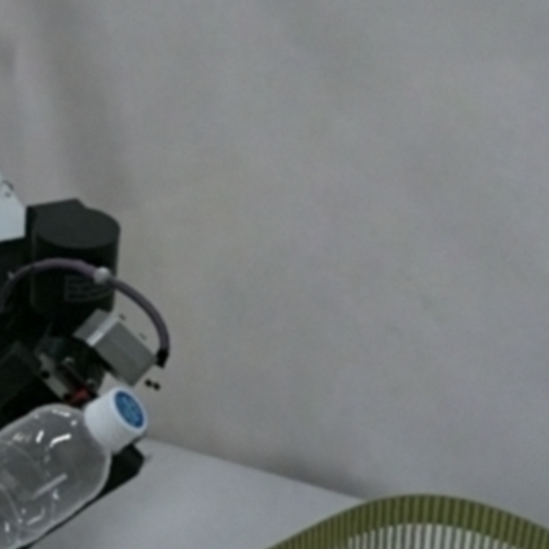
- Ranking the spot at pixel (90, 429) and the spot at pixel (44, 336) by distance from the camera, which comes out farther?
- the spot at pixel (44, 336)
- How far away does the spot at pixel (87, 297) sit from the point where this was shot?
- approximately 35.9 in
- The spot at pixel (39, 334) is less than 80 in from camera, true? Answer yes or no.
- yes
